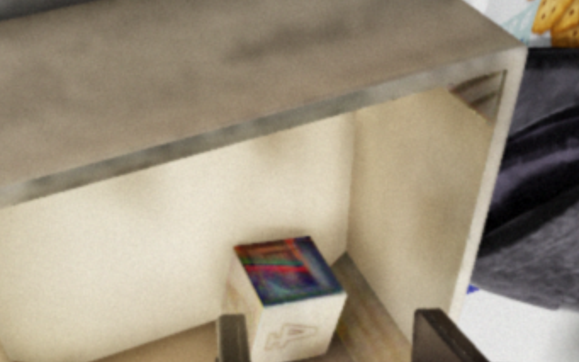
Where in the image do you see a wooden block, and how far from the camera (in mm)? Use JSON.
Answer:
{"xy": [281, 281], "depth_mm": 210}

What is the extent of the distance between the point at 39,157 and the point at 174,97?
0.027 m

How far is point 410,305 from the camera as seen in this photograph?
0.208 meters

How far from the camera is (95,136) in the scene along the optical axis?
0.376 feet

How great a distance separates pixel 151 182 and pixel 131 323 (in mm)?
60

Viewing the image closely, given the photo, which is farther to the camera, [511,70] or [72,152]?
[511,70]

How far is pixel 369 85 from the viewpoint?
12.5 cm

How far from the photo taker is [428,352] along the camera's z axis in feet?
0.512

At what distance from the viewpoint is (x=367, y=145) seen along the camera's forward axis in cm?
20.5

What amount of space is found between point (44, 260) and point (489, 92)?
130 mm

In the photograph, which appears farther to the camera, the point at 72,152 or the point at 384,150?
the point at 384,150

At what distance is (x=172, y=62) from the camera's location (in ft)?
0.436

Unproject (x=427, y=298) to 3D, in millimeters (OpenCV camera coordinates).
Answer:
(39, 34, 196)

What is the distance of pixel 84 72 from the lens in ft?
0.429

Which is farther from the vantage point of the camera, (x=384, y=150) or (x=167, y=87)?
(x=384, y=150)

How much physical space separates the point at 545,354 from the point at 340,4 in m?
0.301

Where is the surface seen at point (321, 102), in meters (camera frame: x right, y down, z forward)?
(0.006, -0.014, 0.122)

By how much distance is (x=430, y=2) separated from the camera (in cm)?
14.9
